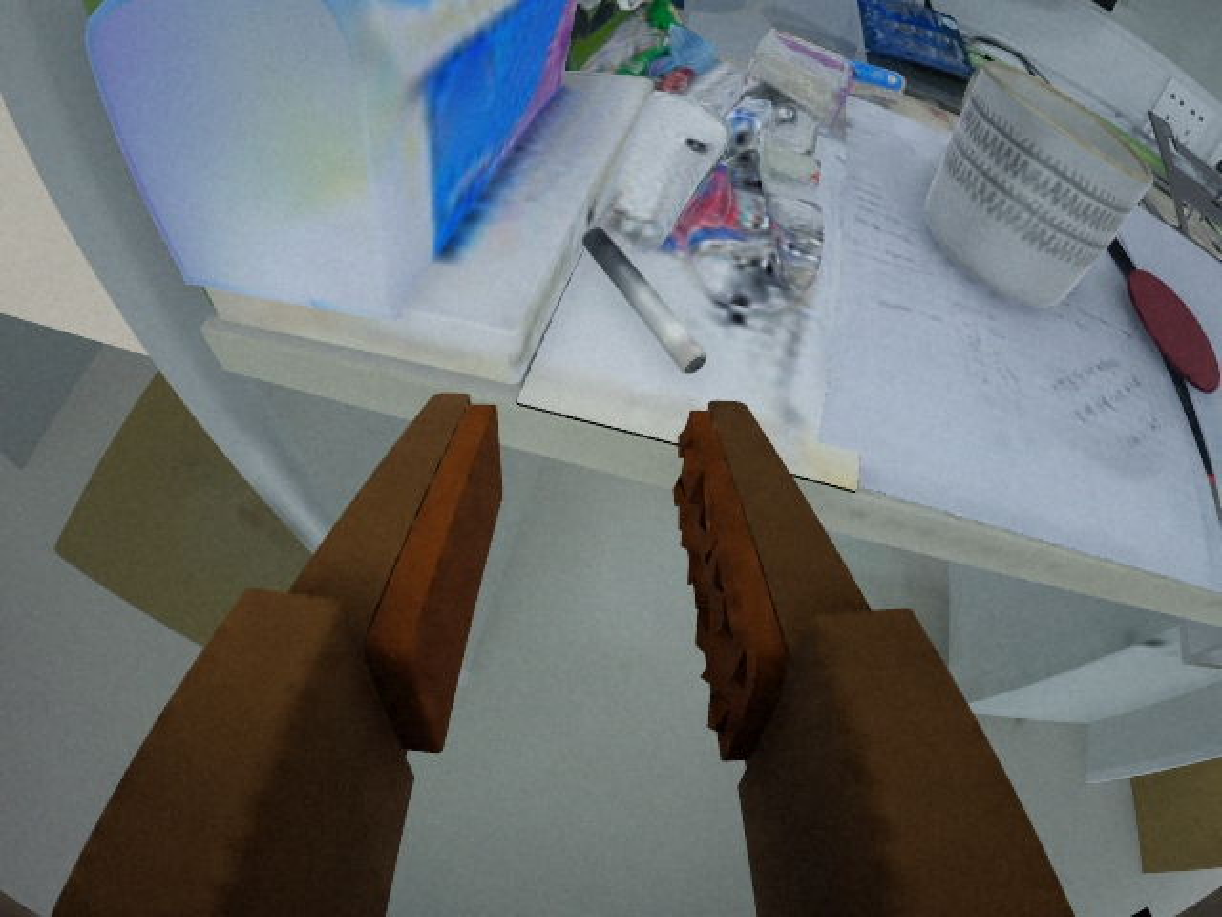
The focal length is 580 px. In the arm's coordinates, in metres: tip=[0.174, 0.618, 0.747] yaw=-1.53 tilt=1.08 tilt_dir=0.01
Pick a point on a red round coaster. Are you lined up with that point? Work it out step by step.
Red round coaster: at (1180, 341)
Spot straight below the gripper: (560, 747)
Offset right in the image ≈ 0.335 m
Offset up in the image ≈ 0.136 m
Image right, in the arm's axes = (cos(yaw), sin(yaw)) = (cos(-1.53), sin(-1.53)) = (0.041, -0.999)
Image up, in the arm's axes = (-sin(yaw), cos(yaw)) = (0.999, 0.041)
Move = offset right × image right + offset up × image up = 0.335 × (0.041, -0.999) + 0.136 × (0.999, 0.041) = (0.150, -0.329) m
New position = tip + move = (0.174, 0.618) + (0.150, -0.329) = (0.324, 0.289) m
Length of the move = √(0.150² + (-0.329)²) = 0.362 m
Lined up (within 0.02 m)? 0.362 ≥ 0.02, so no
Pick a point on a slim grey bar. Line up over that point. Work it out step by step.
Slim grey bar: at (694, 360)
Spot straight below the gripper: (560, 747)
Offset right in the image ≈ 0.032 m
Offset up in the image ≈ 0.075 m
Image right, in the arm's axes = (cos(yaw), sin(yaw)) = (cos(-1.53), sin(-1.53)) = (0.041, -0.999)
Image up, in the arm's axes = (-sin(yaw), cos(yaw)) = (0.999, 0.041)
Move = offset right × image right + offset up × image up = 0.032 × (0.041, -0.999) + 0.075 × (0.999, 0.041) = (0.076, -0.029) m
New position = tip + move = (0.174, 0.618) + (0.076, -0.029) = (0.250, 0.589) m
Length of the move = √(0.076² + (-0.029)²) = 0.081 m
Lined up before moving (within 0.02 m)? 0.081 ≥ 0.02, so no
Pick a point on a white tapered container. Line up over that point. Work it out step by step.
White tapered container: at (694, 134)
Spot straight below the gripper: (560, 747)
Offset right in the image ≈ 0.042 m
Offset up in the image ≈ 0.205 m
Image right, in the arm's axes = (cos(yaw), sin(yaw)) = (cos(-1.53), sin(-1.53)) = (0.041, -0.999)
Image up, in the arm's axes = (-sin(yaw), cos(yaw)) = (0.999, 0.041)
Move = offset right × image right + offset up × image up = 0.042 × (0.041, -0.999) + 0.205 × (0.999, 0.041) = (0.207, -0.034) m
New position = tip + move = (0.174, 0.618) + (0.207, -0.034) = (0.381, 0.584) m
Length of the move = √(0.207² + (-0.034)²) = 0.210 m
Lined up before moving (within 0.02 m)? 0.210 ≥ 0.02, so no
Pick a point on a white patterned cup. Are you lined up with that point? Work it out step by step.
White patterned cup: at (1026, 201)
Spot straight below the gripper: (560, 747)
Offset right in the image ≈ 0.165 m
Offset up in the image ≈ 0.140 m
Image right, in the arm's axes = (cos(yaw), sin(yaw)) = (cos(-1.53), sin(-1.53)) = (0.041, -0.999)
Image up, in the arm's axes = (-sin(yaw), cos(yaw)) = (0.999, 0.041)
Move = offset right × image right + offset up × image up = 0.165 × (0.041, -0.999) + 0.140 × (0.999, 0.041) = (0.147, -0.159) m
New position = tip + move = (0.174, 0.618) + (0.147, -0.159) = (0.321, 0.459) m
Length of the move = √(0.147² + (-0.159)²) = 0.217 m
Lined up (within 0.02 m)? 0.217 ≥ 0.02, so no
